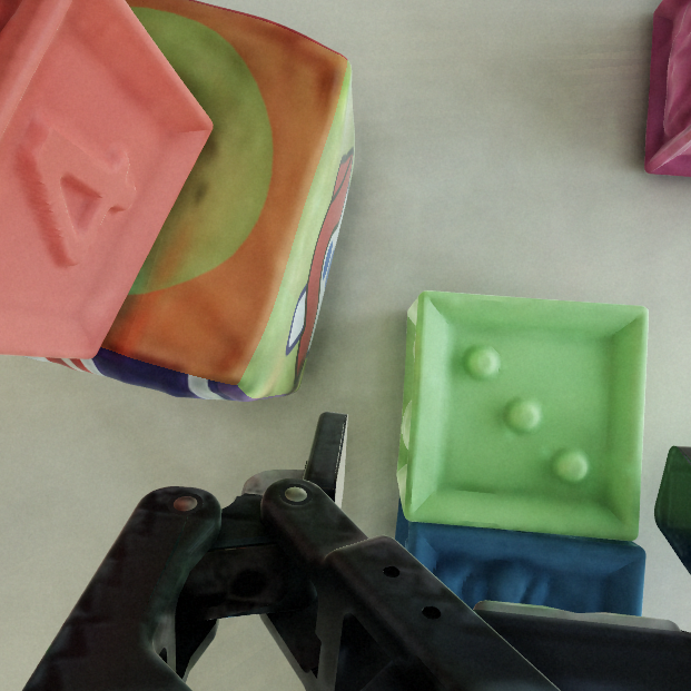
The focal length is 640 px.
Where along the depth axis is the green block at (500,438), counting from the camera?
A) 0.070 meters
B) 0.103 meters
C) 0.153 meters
C) 0.153 meters
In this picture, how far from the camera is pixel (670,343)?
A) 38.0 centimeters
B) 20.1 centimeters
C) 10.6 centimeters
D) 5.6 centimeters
B) 20.1 centimeters
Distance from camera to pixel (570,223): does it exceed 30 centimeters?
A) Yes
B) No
B) No
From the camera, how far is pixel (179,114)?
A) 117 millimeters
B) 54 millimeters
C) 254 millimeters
A) 117 millimeters
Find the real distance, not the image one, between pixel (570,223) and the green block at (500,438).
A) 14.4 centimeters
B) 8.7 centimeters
B) 8.7 centimeters
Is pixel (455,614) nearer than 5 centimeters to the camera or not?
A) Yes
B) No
B) No
